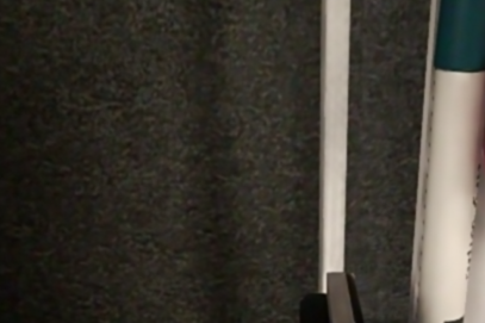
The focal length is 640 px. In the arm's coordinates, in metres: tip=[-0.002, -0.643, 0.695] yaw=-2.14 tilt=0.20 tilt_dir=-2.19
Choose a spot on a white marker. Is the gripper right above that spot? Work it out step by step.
White marker: pixel (452, 205)
Going straight down, the gripper lands at: (219, 68)
Gap right in the picture ≈ 0.016 m
Gap up in the picture ≈ 0.019 m, ignoring height (the point only appears below the landing spot because of the viewpoint)
Picture right, in the arm's axes = (cos(yaw), sin(yaw)) = (cos(-2.14), sin(-2.14)) = (-0.539, -0.842)
Picture up, in the arm's axes = (-sin(yaw), cos(yaw)) = (0.842, -0.539)
Move = gap right * picture right + gap up * picture up = 0.016 * (-0.539, -0.842) + 0.019 * (0.842, -0.539) = (0.007, -0.024) m
Target = tip + move = (-0.002, -0.643) + (0.007, -0.024) = (0.005, -0.667) m
Length of the move = sqrt(0.007^2 + (-0.024)^2) = 0.025 m
Lined up (within 0.02 m)? 0.025 >= 0.02, so no
